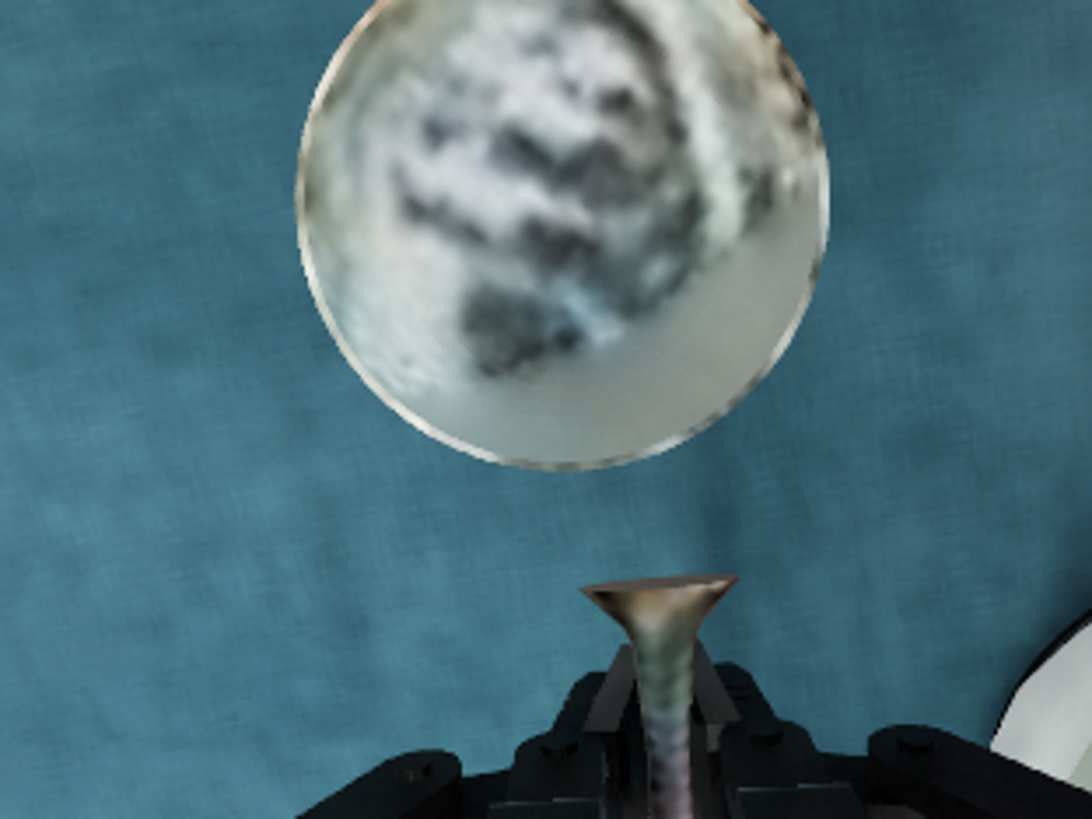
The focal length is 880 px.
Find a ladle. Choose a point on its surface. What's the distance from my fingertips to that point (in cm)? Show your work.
Where the fingertips would meet: at (662, 710), depth ≈ 15.5 cm
Ladle: at (586, 96), depth ≈ 13.8 cm
Forward = object depth − fingertip depth = 13.8 − 15.5 = -1.7 cm
Right of the fingertips ≈ -1.3 cm
Down from the fingertips ≈ -10.0 cm
Straight-line distance = √(forward² + right² + down²) = √((-1.7)² + (-1.3)² + (-10.0)²) = 10.2 cm
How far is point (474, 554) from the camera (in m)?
0.25
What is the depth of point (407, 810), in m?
0.10
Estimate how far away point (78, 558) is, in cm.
25.3
